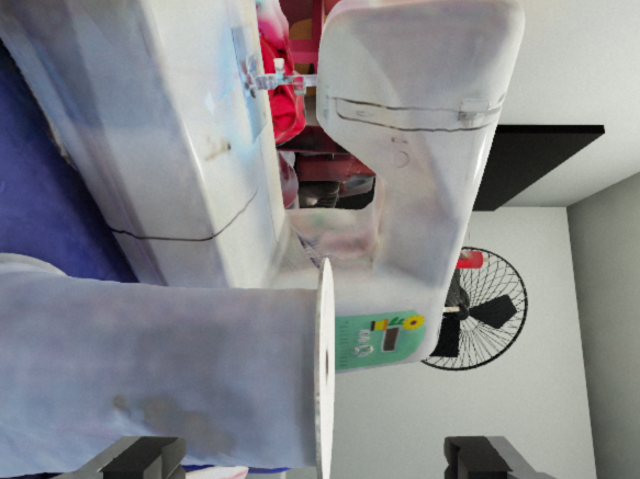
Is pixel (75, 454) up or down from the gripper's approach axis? down
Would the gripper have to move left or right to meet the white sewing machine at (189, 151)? left
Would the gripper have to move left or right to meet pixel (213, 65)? left
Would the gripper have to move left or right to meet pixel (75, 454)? left
